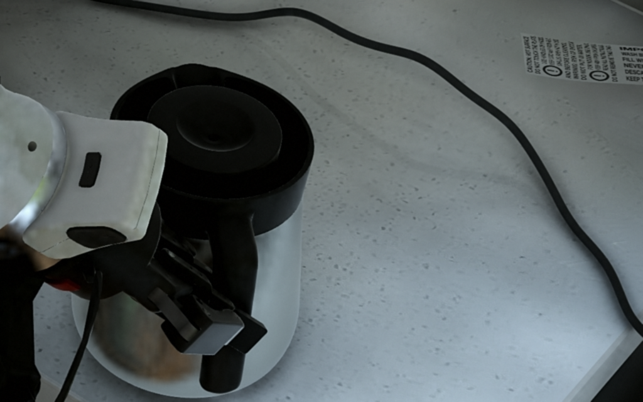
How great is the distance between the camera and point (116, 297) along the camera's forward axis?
1.332 metres

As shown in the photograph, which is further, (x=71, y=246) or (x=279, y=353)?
(x=279, y=353)

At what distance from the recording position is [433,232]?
1.523 metres

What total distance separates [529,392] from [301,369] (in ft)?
0.521

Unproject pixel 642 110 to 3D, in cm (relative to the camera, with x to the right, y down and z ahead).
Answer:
(25.9, -7.3, 164.7)

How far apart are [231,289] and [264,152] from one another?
96mm

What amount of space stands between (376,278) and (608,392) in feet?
0.716

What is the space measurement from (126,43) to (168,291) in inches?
20.11

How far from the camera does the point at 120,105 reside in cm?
131.8

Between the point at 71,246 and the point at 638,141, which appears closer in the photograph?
the point at 71,246

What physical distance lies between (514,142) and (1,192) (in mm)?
608

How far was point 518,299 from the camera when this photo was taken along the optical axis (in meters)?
1.478

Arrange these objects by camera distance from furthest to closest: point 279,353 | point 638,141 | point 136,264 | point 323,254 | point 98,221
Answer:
point 638,141 > point 323,254 > point 279,353 > point 136,264 > point 98,221

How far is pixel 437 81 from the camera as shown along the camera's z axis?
65.06 inches

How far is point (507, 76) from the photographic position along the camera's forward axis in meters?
1.664

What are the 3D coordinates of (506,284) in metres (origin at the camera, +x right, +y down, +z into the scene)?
(0.135, 0.061, 1.489)

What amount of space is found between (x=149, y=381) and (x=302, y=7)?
464 millimetres

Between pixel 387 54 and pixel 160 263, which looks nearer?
pixel 160 263

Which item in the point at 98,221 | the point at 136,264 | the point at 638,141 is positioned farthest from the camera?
the point at 638,141

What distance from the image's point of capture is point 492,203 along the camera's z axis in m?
1.551

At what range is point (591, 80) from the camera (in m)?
1.624

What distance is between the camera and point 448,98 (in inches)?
64.49

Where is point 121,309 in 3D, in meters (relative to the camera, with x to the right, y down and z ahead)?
(-0.130, 0.071, 1.332)
